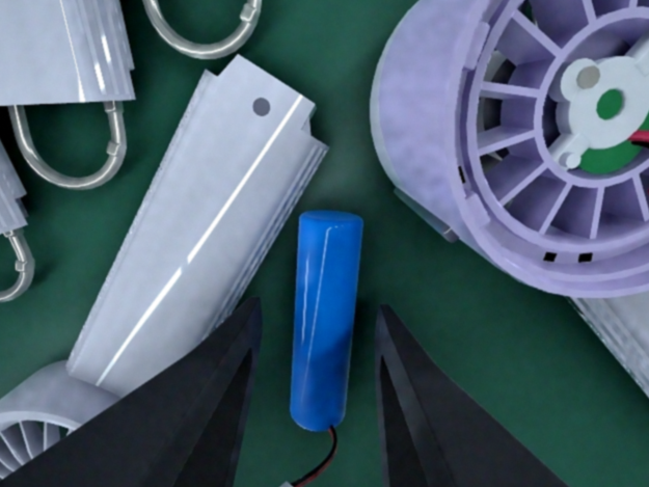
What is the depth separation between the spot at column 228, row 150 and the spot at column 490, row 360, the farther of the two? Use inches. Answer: 1.2 inches.
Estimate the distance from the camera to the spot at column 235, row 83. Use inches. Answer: 3.7 inches.
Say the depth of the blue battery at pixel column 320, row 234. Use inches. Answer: 3.8 inches.
